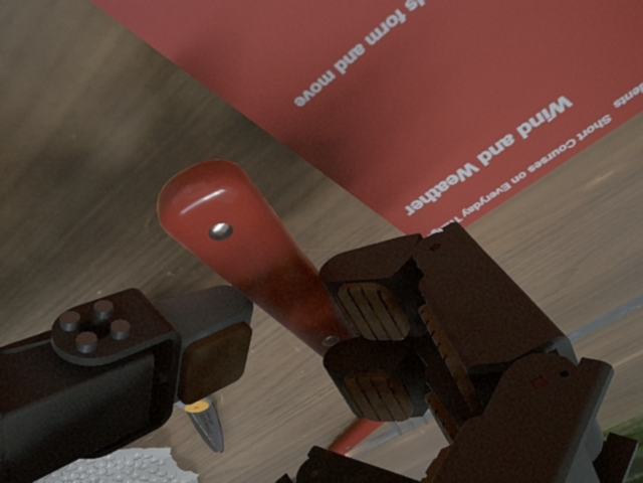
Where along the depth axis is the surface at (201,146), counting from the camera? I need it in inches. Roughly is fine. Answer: About 9 in from the camera.
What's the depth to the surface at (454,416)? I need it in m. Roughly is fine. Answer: The surface at (454,416) sits about 0.12 m away.
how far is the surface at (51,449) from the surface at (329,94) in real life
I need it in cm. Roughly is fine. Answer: Around 12 cm, point to point.
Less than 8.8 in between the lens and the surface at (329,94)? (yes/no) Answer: yes
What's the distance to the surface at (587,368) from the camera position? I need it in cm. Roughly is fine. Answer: It's roughly 9 cm from the lens.
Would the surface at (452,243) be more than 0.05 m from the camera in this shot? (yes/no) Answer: yes
